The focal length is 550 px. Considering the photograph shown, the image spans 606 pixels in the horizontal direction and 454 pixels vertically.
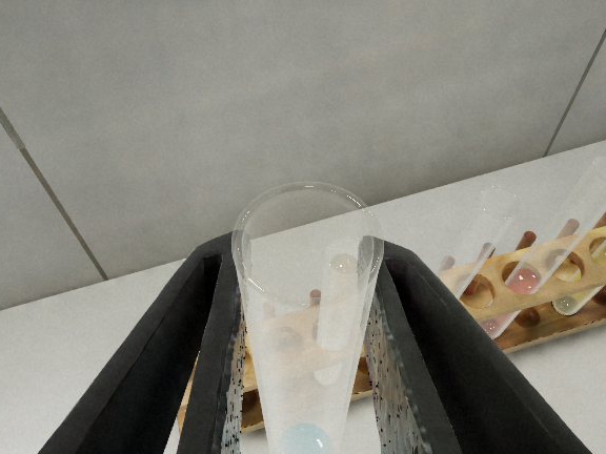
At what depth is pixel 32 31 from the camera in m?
0.261

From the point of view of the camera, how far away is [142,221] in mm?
396

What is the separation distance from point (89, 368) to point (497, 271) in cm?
28.2

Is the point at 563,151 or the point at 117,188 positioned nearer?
the point at 117,188

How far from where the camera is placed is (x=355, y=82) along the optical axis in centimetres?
35.6

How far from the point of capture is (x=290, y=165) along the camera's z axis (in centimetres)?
40.0

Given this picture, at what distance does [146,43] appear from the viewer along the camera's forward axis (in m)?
0.286

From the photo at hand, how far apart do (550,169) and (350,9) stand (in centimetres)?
26.5

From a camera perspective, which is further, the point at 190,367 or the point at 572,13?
the point at 572,13

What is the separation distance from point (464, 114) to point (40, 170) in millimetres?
299

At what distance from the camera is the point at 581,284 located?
32.0cm

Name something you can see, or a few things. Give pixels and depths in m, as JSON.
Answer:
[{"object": "test tube", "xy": [315, 295], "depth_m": 0.091}]

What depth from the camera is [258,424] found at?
0.350m

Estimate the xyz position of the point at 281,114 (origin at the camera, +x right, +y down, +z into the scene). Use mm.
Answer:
(-14, -74, 357)

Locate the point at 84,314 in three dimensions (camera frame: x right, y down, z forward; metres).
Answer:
(-0.164, 0.066, 0.411)

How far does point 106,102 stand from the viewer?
307mm

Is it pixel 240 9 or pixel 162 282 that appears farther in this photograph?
pixel 162 282

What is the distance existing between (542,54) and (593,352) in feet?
0.700
